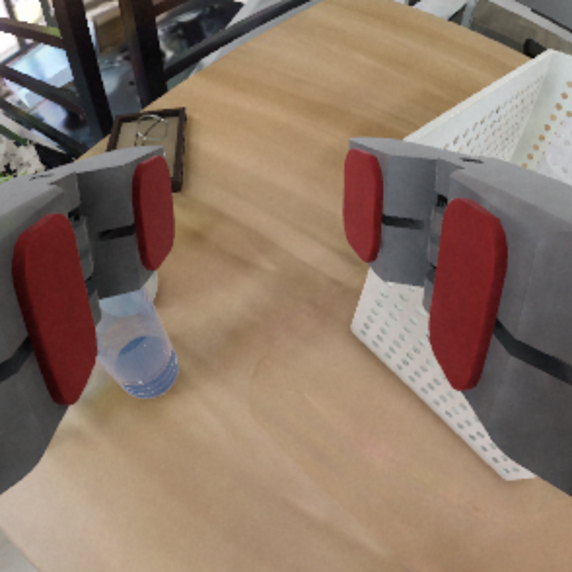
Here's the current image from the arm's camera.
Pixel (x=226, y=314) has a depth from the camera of 0.41 m.
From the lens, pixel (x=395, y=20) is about 0.79 m away.
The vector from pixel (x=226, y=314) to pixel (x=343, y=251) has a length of 0.14 m.
